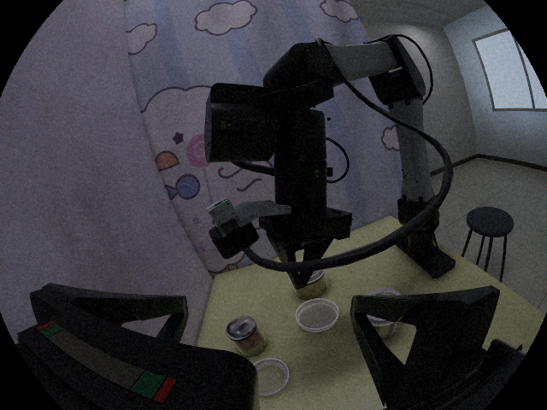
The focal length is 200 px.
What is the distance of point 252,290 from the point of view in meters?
0.496

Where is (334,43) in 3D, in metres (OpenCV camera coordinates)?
(0.187, -0.496, 0.461)

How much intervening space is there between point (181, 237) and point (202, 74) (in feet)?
1.479

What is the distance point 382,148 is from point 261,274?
21.21 inches

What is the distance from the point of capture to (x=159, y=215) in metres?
0.424

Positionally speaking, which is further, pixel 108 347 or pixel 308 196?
pixel 308 196

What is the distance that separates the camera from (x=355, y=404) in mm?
160

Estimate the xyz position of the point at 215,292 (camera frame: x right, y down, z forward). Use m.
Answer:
(-0.166, 0.252, 0.530)

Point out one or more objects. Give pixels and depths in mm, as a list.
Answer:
- small cylindrical container (244,339): 280 mm

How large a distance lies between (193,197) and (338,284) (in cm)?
44.4

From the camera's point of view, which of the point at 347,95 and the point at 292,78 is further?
the point at 347,95

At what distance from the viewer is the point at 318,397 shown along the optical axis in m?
0.190

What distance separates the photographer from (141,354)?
0.022 metres

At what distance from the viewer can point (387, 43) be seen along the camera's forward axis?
22.9 cm

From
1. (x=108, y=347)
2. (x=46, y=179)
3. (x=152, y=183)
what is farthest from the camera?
(x=152, y=183)

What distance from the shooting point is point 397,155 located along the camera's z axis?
57.5cm

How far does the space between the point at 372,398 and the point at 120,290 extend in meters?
0.392

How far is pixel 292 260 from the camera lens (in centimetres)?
21.9
